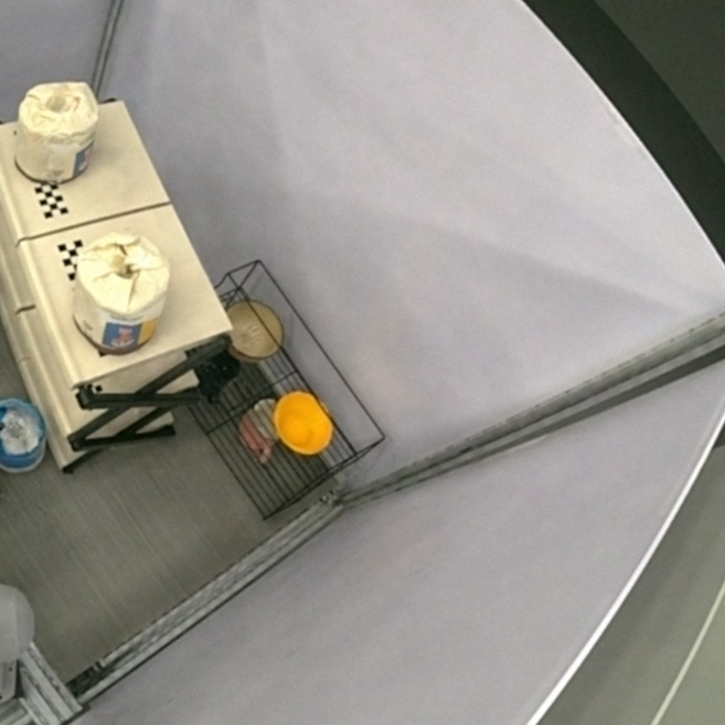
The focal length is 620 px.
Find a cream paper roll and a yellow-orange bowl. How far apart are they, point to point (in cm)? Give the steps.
Cream paper roll: at (43, 120), depth ≈ 70.6 cm
Yellow-orange bowl: at (300, 416), depth ≈ 121.2 cm
Gap in the image plane ≈ 51.8 cm
Depth gap = 121.2 - 70.6 = 50.6 cm
Distance = sqrt(gap in the image plane^2 + depth gap^2) = sqrt(51.8^2 + 50.6^2) = 72.4 cm
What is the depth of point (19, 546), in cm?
101.3
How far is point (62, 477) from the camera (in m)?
1.094
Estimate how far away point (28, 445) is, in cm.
96.5
